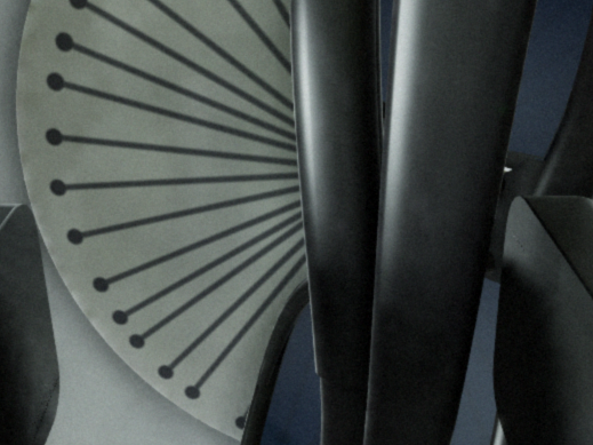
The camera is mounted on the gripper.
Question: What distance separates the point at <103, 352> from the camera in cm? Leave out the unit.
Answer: 14

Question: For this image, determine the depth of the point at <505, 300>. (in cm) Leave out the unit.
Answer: 7

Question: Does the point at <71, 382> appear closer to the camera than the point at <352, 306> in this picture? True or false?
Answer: false

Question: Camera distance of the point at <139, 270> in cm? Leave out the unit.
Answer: 12

